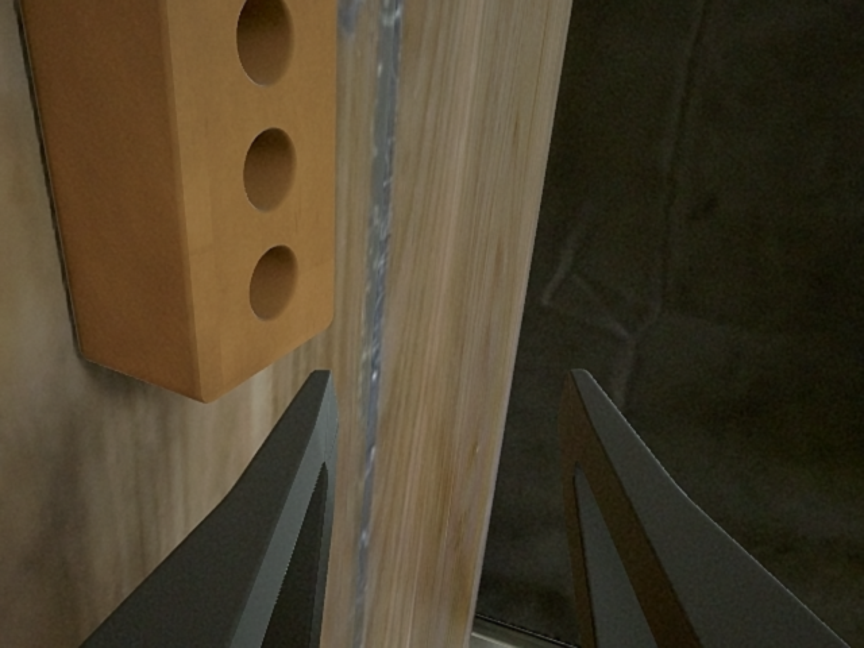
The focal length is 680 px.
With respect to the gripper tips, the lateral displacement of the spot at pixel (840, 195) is twenty-seven centimetres to the right.
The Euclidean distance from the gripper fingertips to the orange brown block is seven centimetres.
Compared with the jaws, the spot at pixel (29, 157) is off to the left.
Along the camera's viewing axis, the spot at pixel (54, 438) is seventeen centimetres out.
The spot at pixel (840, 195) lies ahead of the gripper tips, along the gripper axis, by thirty-one centimetres.
